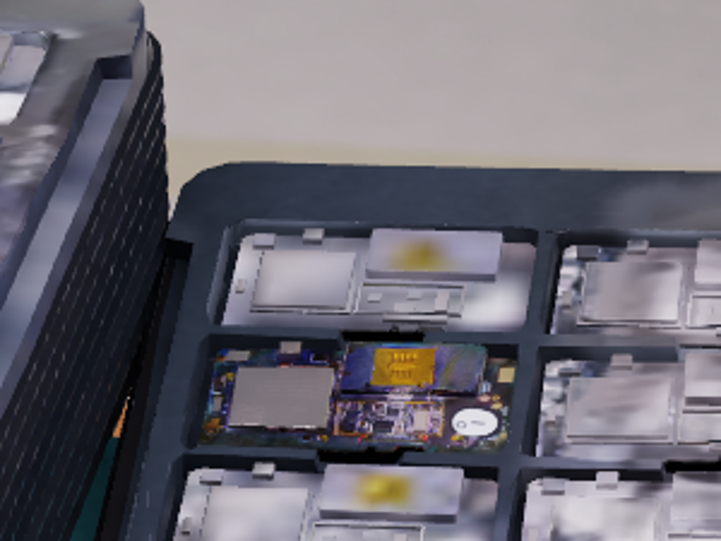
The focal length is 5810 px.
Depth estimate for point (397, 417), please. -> 240 cm, roughly.
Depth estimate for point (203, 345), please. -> 244 cm, roughly.
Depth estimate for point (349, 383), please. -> 241 cm, roughly.
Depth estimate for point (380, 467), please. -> 237 cm, roughly.
